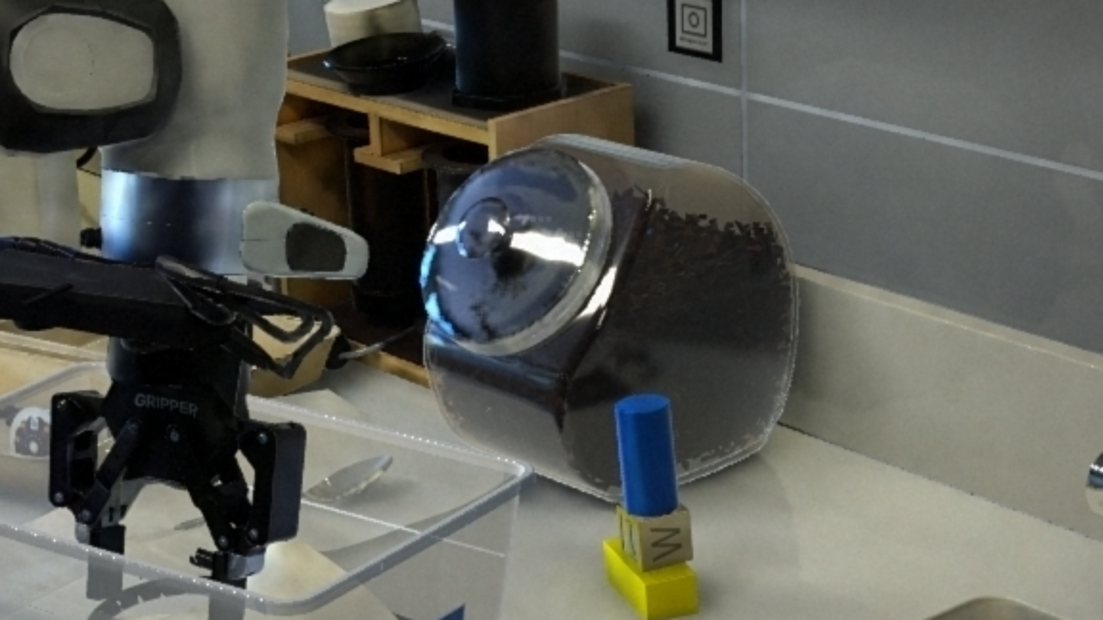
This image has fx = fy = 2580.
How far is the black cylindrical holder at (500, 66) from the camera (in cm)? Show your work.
Real size ≈ 6.6 cm
Opposite edges: (456, 37), (559, 37)
Apparent size = 559 - 456 = 103 px
Depth = focal length × real size / apparent size = 2580 × 6.6 / 103 = 165.3 cm
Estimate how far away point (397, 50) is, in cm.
175.3
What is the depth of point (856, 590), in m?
1.406
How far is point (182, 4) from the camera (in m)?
1.214
